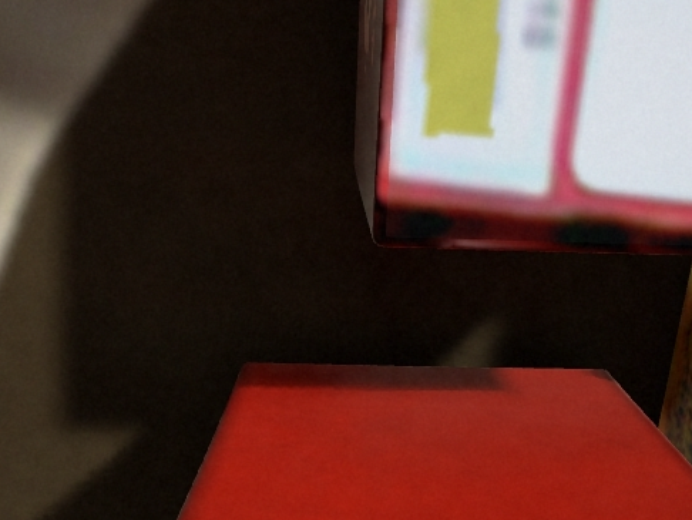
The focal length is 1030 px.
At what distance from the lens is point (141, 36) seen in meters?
0.183

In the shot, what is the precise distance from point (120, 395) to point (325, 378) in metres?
0.050

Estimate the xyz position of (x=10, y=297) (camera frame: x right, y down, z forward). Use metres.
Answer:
(-0.062, 0.007, 0.191)

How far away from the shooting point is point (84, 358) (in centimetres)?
19.3

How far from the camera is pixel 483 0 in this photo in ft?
0.323

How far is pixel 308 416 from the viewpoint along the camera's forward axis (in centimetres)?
14.3

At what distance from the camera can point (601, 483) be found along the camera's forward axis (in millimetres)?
119

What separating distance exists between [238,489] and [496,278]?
0.088 metres

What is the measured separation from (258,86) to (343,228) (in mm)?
30

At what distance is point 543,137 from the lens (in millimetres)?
101

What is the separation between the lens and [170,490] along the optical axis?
197mm

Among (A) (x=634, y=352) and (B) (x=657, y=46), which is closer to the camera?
(B) (x=657, y=46)

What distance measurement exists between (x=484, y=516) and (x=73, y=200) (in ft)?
0.358

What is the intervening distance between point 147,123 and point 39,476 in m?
0.070

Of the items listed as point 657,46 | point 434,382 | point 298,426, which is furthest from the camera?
point 434,382

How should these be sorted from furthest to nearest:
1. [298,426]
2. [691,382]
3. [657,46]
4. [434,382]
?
[691,382] → [434,382] → [298,426] → [657,46]

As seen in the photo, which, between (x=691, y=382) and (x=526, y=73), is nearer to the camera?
(x=526, y=73)

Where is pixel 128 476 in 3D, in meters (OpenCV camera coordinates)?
(-0.041, 0.041, 0.196)

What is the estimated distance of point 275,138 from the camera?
18.7 cm

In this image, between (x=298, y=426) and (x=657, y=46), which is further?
(x=298, y=426)

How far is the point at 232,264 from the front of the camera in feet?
0.625

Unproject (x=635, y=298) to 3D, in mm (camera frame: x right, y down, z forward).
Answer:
(55, 7, 192)

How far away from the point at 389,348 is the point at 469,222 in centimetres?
9.3
